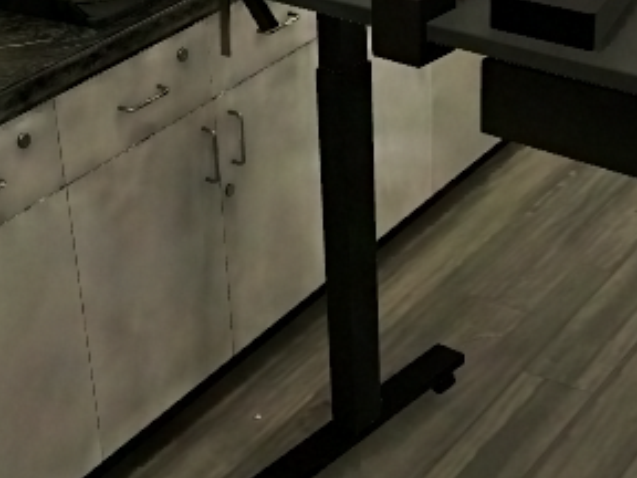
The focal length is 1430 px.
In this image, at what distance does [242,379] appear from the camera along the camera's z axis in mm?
2965

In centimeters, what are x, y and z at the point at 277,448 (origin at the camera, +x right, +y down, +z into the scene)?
(-7.9, 40.4, 275.6)

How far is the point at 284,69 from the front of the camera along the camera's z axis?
108.41 inches

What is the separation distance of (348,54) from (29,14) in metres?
0.546

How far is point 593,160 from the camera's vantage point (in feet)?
5.854

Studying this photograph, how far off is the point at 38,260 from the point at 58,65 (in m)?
0.318

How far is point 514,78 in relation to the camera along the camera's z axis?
1816mm

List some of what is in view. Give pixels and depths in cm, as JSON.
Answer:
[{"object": "base cabinet door", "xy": [169, 337], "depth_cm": 264.1}]

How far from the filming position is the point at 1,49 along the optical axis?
2256 millimetres

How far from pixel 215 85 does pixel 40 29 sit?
37.5 cm

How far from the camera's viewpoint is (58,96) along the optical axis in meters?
2.227

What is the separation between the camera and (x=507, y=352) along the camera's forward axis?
9.915 feet

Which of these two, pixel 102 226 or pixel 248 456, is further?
pixel 248 456

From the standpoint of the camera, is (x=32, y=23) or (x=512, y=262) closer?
(x=32, y=23)

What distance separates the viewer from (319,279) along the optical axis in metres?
3.066

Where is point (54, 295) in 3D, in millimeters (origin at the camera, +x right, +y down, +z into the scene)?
(-436, 93, 2330)

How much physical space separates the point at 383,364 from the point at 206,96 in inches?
29.82

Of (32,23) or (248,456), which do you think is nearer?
(32,23)
